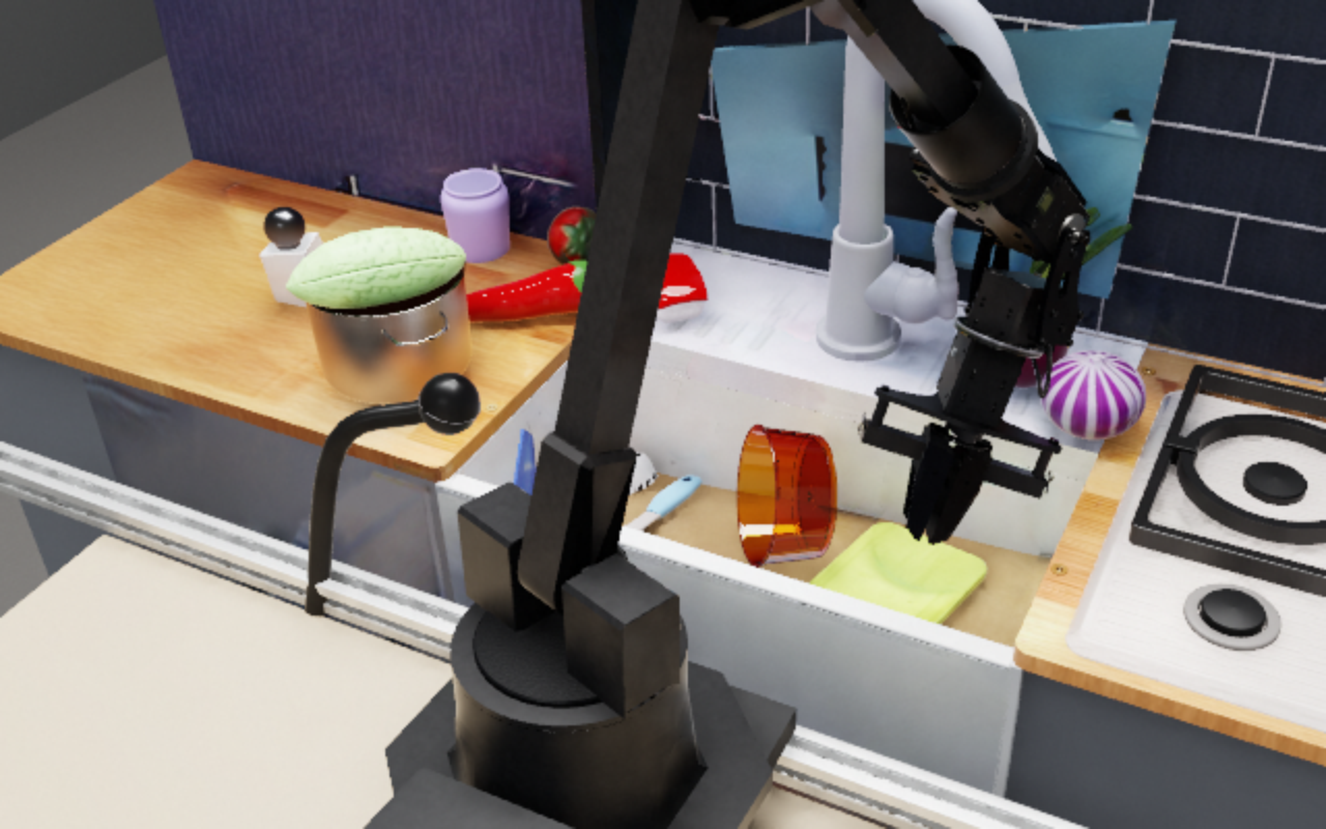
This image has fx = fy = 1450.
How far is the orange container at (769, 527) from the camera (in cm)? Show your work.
Real span: about 7.6 cm
Edge pixels: (787, 431), (787, 561)
Span in the image = 561 - 431 = 130 px
Distance = focal length * real span / span in the image = 1450 * 7.6 / 130 = 84.8 cm
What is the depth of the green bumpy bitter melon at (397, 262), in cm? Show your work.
Real span: about 10.3 cm
Edge pixels: (288, 282), (463, 251)
Span in the image = sqrt((463 - 288)^2 + (282 - 251)^2) = 178 px
Distance = focal length * real span / span in the image = 1450 * 10.3 / 178 = 83.9 cm
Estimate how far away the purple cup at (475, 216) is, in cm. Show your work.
Real span: about 6.6 cm
Edge pixels: (475, 168), (475, 263)
Span in the image = 263 - 168 = 95 px
Distance = focal length * real span / span in the image = 1450 * 6.6 / 95 = 100.7 cm
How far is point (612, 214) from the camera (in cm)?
50.4
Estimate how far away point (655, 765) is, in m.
0.567
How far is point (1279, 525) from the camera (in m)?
0.731
